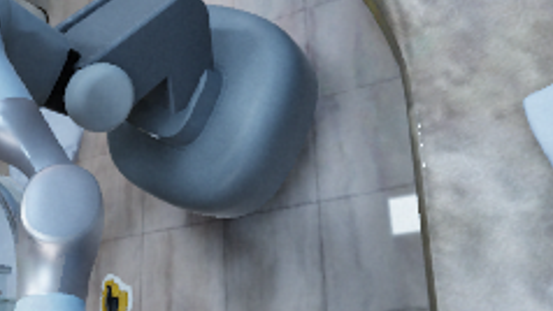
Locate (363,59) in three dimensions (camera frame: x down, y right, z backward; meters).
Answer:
(-0.270, 0.246, -1.581)

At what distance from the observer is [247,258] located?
1.595m

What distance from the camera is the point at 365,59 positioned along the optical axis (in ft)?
5.173

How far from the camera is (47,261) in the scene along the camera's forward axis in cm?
62.7

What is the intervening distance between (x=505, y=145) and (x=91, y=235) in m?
0.455

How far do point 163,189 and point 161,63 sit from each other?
13.68 inches

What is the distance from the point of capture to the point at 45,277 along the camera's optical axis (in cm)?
62.4

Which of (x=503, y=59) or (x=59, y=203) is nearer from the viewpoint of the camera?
(x=503, y=59)

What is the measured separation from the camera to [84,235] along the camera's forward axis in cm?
64.1

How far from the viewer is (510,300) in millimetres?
517

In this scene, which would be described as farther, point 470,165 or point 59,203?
point 59,203

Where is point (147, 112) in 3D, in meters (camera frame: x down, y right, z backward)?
(-0.109, -0.322, -1.462)

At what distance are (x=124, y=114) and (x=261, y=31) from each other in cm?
44.3

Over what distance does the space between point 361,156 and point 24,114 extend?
0.943 m

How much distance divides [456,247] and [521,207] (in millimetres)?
73

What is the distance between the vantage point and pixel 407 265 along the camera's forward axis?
1366 millimetres

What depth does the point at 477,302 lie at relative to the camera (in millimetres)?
531

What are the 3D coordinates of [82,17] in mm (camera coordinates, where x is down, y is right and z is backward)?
(-312, -434, -1316)

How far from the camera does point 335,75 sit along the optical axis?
1612 mm

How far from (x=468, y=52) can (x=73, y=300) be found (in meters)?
0.502
